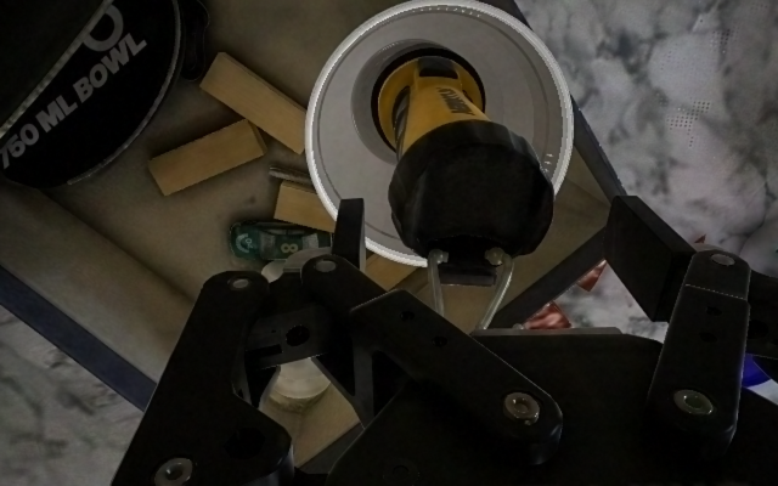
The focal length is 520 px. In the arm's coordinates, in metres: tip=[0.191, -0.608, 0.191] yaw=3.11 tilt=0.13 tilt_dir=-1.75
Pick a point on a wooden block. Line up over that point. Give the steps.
Wooden block: at (231, 77)
Where the gripper would land: (426, 128)
Offset right in the image: about -0.123 m
Offset up in the image: about 0.033 m
Image right, in the arm's axes = (cos(yaw), sin(yaw)) = (cos(3.11), sin(3.11)) = (-1.000, 0.032)
Image up, in the arm's axes = (-sin(yaw), cos(yaw)) = (-0.032, -1.000)
Move = offset right * image right + offset up * image up = -0.123 * (-1.000, 0.032) + 0.033 * (-0.032, -1.000) = (0.122, -0.037) m
Goal = tip + move = (0.191, -0.608) + (0.122, -0.037) = (0.313, -0.645) m
Length of the move = sqrt(0.122^2 + (-0.037)^2) = 0.127 m
Lined up already (within 0.02 m)? 0.127 >= 0.02, so no
